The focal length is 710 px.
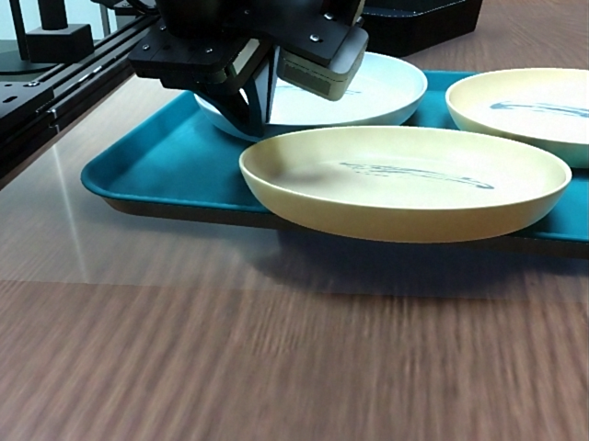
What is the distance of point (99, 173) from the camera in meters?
0.463

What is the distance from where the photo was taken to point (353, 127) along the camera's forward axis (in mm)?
492

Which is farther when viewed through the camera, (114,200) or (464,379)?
(114,200)

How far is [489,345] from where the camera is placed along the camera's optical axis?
311 mm

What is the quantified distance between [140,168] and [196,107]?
12.7cm

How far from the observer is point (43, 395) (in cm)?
29.0

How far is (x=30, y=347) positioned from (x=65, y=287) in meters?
0.051

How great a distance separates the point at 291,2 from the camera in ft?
1.329

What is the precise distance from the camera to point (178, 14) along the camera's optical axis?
0.409 meters

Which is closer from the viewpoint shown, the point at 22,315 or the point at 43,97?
the point at 22,315

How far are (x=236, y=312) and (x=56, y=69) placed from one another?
43.8 cm

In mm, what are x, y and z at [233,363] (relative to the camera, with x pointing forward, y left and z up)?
(306, 26, -61)

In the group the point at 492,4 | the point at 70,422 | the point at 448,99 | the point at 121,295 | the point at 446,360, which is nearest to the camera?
the point at 70,422

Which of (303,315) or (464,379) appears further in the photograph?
(303,315)

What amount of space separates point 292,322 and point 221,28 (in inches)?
7.28

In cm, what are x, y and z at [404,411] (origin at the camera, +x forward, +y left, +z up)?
(27.6, -4.3, -7.4)

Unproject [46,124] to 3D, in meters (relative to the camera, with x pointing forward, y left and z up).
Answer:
(0.555, 0.192, 0.075)

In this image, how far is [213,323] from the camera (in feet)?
1.090

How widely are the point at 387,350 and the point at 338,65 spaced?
165 millimetres

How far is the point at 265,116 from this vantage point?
485 mm

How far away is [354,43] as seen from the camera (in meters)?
0.404

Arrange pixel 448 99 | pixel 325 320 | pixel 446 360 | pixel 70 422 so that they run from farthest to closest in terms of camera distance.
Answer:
pixel 448 99
pixel 325 320
pixel 446 360
pixel 70 422

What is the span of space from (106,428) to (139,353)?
0.047 metres
